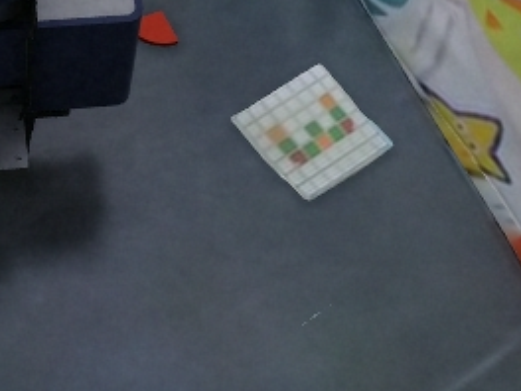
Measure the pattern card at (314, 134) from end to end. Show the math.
Real size ≈ 7.7 cm
Edge pixels: (276, 88), (350, 177)
Apparent size = √((350 − 276)² + (177 − 88)²) = 116 px
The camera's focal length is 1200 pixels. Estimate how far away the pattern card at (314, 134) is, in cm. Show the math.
Distance from the camera = focal length × real size ÷ apparent size = 1200 × 7.7 ÷ 116 = 79.7 cm
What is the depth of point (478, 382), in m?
0.722
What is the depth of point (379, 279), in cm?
74.5
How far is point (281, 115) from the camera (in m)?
0.788
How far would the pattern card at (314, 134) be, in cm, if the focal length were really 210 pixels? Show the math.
Distance from the camera = focal length × real size ÷ apparent size = 210 × 7.7 ÷ 116 = 13.9 cm
